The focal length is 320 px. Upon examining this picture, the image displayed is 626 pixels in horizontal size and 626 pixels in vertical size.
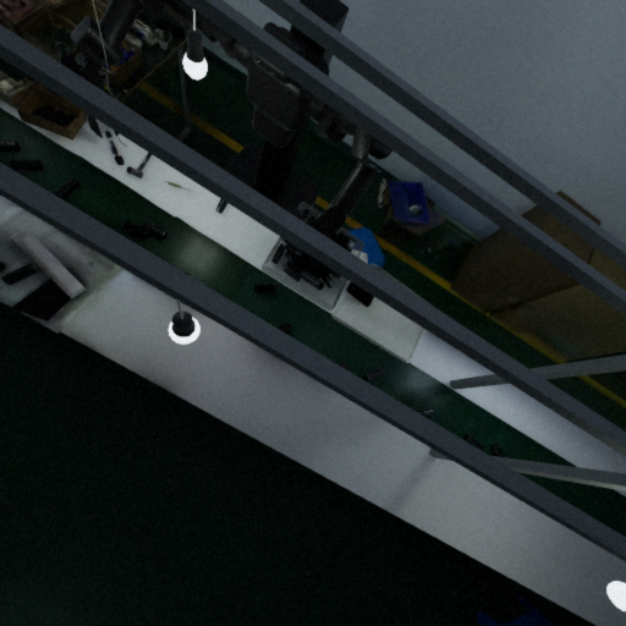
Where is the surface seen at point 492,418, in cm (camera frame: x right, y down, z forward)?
(89.4, 52.8, 161.4)

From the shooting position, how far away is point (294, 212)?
1219 millimetres

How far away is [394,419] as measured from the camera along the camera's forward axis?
1.602ft

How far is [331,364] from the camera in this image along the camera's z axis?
0.48 m

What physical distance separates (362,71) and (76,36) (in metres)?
1.03

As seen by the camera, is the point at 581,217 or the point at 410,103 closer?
the point at 410,103

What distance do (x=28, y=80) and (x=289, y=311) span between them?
1.42 meters

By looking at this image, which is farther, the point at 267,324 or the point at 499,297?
the point at 499,297

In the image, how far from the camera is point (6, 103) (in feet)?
4.34

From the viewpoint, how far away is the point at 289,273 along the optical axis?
1441mm

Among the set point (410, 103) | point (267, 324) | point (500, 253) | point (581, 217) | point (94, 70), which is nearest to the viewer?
point (267, 324)

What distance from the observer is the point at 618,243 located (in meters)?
0.82

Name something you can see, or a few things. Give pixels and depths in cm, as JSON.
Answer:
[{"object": "open brown box", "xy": [33, 99], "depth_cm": 133.1}, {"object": "blue container", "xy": [402, 196], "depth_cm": 255.4}]

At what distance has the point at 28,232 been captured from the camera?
1.18m

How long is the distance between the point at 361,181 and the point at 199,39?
1.903 feet

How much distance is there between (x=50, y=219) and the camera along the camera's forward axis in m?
0.43

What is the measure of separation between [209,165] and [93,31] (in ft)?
3.45

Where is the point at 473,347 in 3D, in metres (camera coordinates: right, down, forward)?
(0.286, 0.062, 0.576)
